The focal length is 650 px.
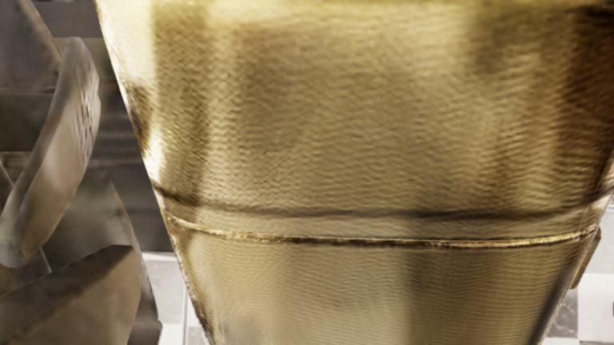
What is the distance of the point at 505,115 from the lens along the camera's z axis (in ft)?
0.242

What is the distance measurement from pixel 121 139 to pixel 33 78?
1.7 cm

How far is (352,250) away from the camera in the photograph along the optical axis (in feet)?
0.307

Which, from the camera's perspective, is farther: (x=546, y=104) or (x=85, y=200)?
(x=85, y=200)

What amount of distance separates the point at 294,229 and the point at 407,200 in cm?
1.6

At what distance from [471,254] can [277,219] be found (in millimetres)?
28

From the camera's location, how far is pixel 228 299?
10.8 centimetres

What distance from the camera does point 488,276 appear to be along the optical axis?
98 mm

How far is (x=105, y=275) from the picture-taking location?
3.71 inches

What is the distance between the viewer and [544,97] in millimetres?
72

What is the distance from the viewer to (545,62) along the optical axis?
6.8 cm

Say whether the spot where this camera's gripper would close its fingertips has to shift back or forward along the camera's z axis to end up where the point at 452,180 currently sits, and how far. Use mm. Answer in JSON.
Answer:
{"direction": "back", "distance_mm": 29}

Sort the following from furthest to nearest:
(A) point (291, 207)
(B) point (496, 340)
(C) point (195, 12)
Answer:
(B) point (496, 340), (A) point (291, 207), (C) point (195, 12)

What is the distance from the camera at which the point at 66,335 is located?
0.084 meters

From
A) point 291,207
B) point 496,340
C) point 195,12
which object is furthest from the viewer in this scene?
point 496,340

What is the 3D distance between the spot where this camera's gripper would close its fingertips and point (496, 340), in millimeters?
24

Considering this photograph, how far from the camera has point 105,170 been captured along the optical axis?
120 mm

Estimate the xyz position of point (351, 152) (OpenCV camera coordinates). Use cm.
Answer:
(0.5, -0.2, 7.9)

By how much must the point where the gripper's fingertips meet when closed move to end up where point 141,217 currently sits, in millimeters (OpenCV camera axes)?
(-45, -10, 22)

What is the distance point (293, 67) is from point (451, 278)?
4.6 cm

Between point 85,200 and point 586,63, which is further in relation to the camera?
point 85,200

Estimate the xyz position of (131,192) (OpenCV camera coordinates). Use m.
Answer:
(-0.034, 0.004, 0.126)

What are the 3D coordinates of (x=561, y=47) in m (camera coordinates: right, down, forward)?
(0.026, -0.013, 0.067)

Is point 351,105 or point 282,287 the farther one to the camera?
point 282,287

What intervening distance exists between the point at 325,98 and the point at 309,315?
0.048m

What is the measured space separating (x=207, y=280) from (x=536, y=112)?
5.8 centimetres

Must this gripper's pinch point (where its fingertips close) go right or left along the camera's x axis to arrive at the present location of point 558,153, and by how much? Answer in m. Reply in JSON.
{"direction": "right", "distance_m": 0.019}
